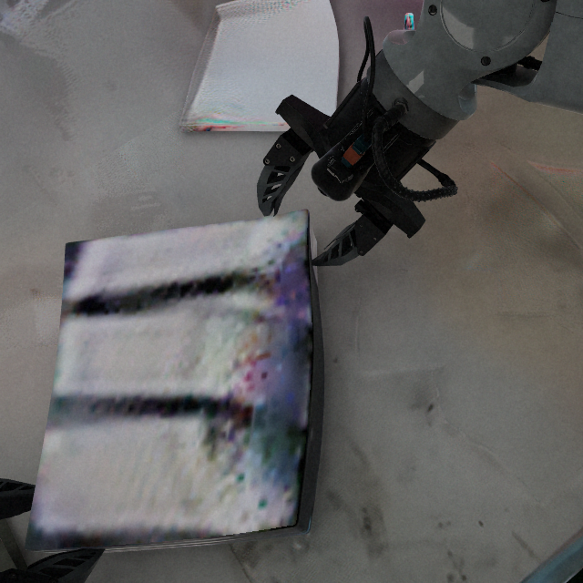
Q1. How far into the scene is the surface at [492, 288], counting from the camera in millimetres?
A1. 580 millimetres

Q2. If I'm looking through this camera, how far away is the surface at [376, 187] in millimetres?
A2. 464 millimetres

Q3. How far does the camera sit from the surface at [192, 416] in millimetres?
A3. 484 millimetres

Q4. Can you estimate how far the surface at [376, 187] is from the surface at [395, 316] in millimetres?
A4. 159 millimetres

